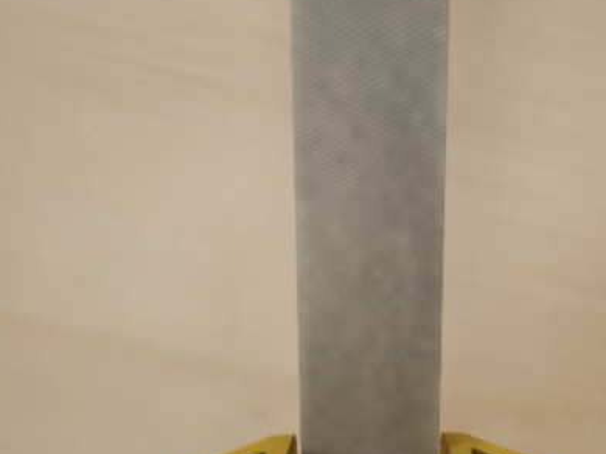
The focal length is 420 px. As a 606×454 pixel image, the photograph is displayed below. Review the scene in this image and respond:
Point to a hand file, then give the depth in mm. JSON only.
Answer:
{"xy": [362, 338], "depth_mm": 75}

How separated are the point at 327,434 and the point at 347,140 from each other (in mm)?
54

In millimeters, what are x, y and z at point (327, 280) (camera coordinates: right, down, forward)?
(5, 10, 75)

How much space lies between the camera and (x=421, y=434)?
0.074 meters

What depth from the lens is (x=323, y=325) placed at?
7.6 cm

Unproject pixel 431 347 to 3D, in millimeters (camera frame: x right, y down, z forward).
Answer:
(23, 22, 73)

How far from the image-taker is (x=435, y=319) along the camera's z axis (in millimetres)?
72

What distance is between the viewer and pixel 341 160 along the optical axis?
0.239 ft

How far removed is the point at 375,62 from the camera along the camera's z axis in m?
0.071

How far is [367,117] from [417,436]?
0.191ft

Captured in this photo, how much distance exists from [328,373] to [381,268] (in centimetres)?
2.2

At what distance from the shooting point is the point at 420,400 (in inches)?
2.91

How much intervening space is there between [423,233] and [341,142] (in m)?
0.021

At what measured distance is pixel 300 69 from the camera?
0.073 m

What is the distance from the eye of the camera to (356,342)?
2.95 inches
